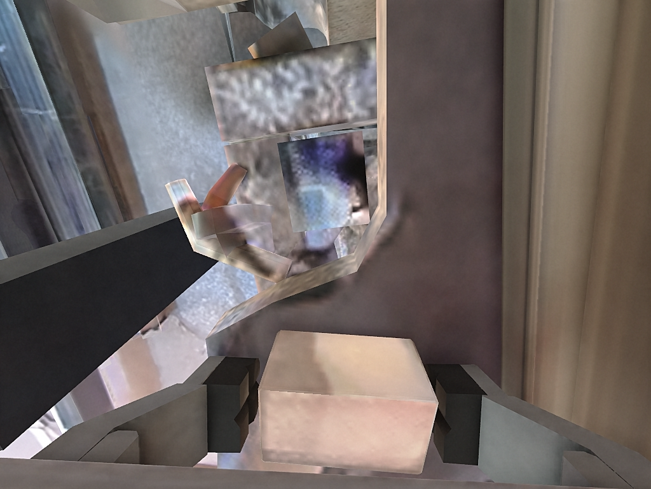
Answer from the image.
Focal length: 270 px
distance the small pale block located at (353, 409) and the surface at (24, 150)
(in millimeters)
Roughly 991 mm.
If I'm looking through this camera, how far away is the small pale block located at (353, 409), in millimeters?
Around 59 mm.
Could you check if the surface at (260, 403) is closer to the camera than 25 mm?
No.
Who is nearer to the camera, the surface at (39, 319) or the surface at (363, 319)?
Pretty sure it's the surface at (363, 319).
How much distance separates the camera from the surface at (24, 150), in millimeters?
That's 655 mm.
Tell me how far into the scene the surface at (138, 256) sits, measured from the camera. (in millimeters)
Maybe 424 mm.
